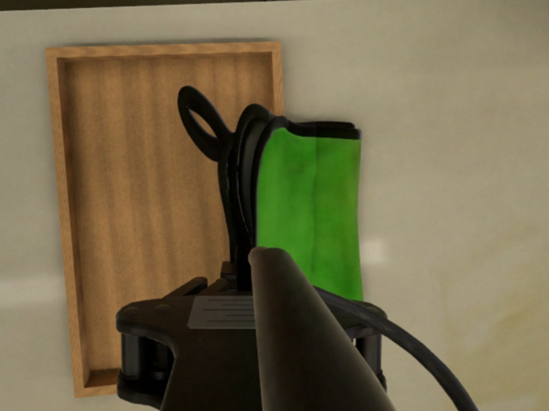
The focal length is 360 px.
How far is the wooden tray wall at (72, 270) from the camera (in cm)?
29.6
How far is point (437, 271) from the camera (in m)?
0.356
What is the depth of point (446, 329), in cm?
36.0
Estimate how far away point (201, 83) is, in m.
0.315
